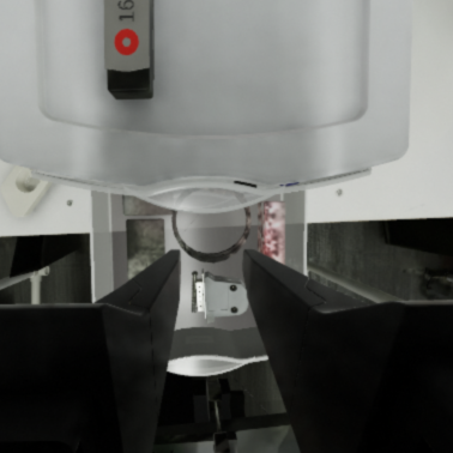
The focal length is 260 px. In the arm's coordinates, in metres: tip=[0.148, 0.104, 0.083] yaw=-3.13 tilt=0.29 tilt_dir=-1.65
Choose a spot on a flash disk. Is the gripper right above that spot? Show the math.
Flash disk: at (132, 7)
Where the gripper would land: (198, 233)
Gap right in the image ~ -0.030 m
Gap up in the image ~ 0.098 m
Image right, in the arm's axes = (cos(yaw), sin(yaw)) = (cos(-3.13), sin(-3.13)) = (-1.000, -0.012)
Image up, in the arm's axes = (-sin(yaw), cos(yaw)) = (0.012, -1.000)
Move = gap right * image right + gap up * image up = -0.030 * (-1.000, -0.012) + 0.098 * (0.012, -1.000) = (0.031, -0.098) m
Target = tip + move = (0.148, 0.104) + (0.031, -0.098) = (0.179, 0.006) m
Distance to move = sqrt(0.031**2 + (-0.098)**2) = 0.103 m
Lined up (within 0.02 m)? 0.103 >= 0.02, so no
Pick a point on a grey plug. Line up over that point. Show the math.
Grey plug: at (228, 296)
Where the gripper would land: (198, 233)
Gap right in the image ~ 0.022 m
Gap up in the image ~ -0.048 m
Image right, in the arm's axes = (cos(yaw), sin(yaw)) = (cos(-3.13), sin(-3.13)) = (-1.000, -0.012)
Image up, in the arm's axes = (-sin(yaw), cos(yaw)) = (0.012, -1.000)
Move = gap right * image right + gap up * image up = 0.022 * (-1.000, -0.012) + (-0.048) * (0.012, -1.000) = (-0.023, 0.048) m
Target = tip + move = (0.148, 0.104) + (-0.023, 0.048) = (0.125, 0.152) m
Distance to move = sqrt((-0.023)**2 + 0.048**2) = 0.053 m
Lined up before the move (within 0.02 m)? 0.053 >= 0.02, so no
